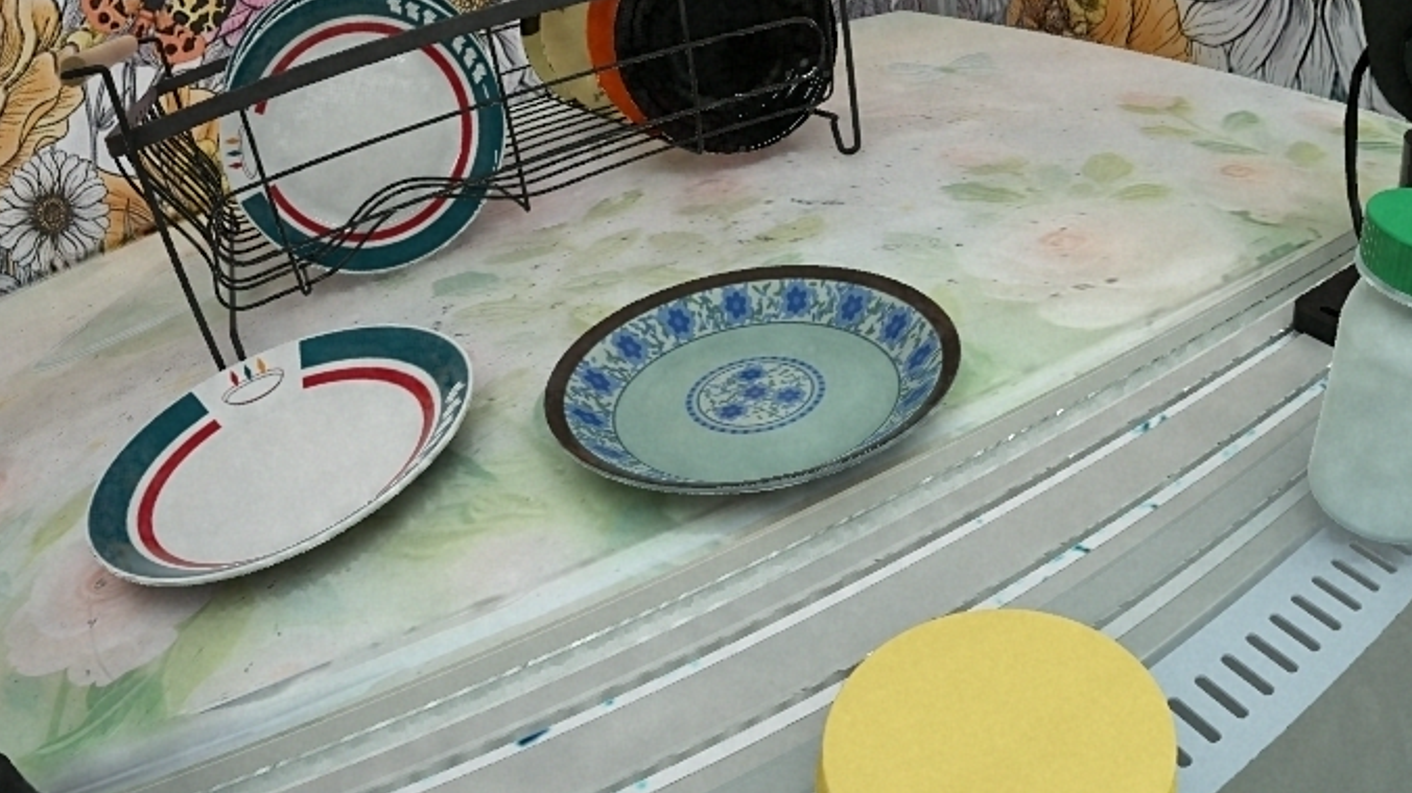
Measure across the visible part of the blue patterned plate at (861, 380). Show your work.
Physical size ≈ 15.1 cm
Edge pixels: (545, 421), (960, 338)
Size in pixels = √((960 − 545)² + (421 − 338)²) = 423 px
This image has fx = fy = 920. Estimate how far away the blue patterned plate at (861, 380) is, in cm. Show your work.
Depth = focal length × physical size / size in pixels = 920 × 15.1 / 423 = 32.8 cm
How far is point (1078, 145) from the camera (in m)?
0.55
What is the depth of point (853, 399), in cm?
32.9
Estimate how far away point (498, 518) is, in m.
0.31
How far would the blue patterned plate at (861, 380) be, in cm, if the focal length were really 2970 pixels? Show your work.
Depth = focal length × physical size / size in pixels = 2970 × 15.1 / 423 = 106.0 cm
